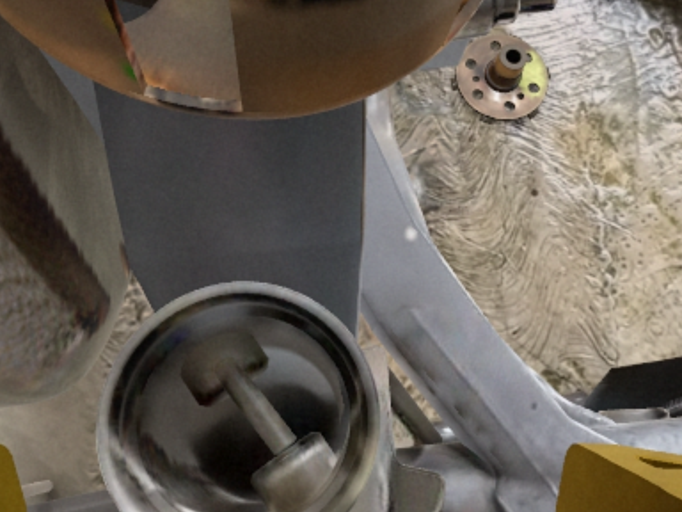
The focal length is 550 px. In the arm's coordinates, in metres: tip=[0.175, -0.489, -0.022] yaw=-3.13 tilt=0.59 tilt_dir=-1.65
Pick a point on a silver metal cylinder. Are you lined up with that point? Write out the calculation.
Silver metal cylinder: pixel (219, 415)
Spot straight below the gripper: (296, 452)
Gap right in the image ~ -0.025 m
Gap up in the image ~ 0.009 m
Image right, in the arm's axes = (cos(yaw), sin(yaw)) = (cos(-3.13), sin(-3.13)) = (-1.000, -0.012)
Image up, in the arm's axes = (-sin(yaw), cos(yaw)) = (0.012, -1.000)
Move = gap right * image right + gap up * image up = -0.025 * (-1.000, -0.012) + 0.009 * (0.012, -1.000) = (0.025, -0.009) m
Goal = tip + move = (0.175, -0.489) + (0.025, -0.009) = (0.200, -0.498) m
Distance to move = sqrt(0.025**2 + (-0.009)**2) = 0.027 m
Lined up (within 0.02 m)? 0.027 >= 0.02, so no
